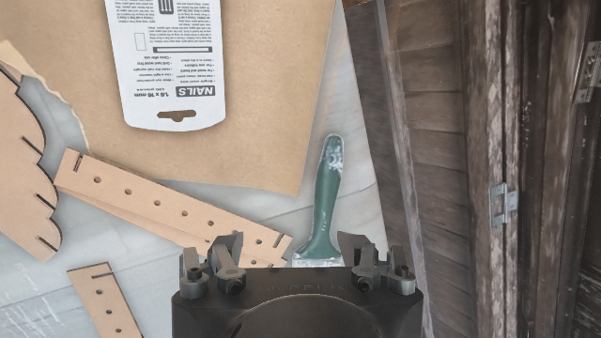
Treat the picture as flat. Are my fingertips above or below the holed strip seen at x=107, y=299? above
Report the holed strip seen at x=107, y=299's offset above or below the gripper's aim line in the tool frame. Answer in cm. down: 7.6 cm
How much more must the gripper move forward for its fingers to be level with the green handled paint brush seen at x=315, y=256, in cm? approximately 6.2 cm
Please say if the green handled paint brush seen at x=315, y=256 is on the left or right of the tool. right
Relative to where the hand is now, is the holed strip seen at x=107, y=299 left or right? left
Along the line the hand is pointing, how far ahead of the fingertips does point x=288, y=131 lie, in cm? approximately 3.0 cm
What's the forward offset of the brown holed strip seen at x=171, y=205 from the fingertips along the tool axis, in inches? approximately 1.5 in
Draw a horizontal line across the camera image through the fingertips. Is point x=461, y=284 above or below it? below
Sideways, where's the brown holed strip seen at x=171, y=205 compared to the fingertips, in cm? left: 9.9 cm
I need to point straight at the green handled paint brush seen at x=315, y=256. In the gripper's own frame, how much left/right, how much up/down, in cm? right: 2.6 cm / down: 4.1 cm
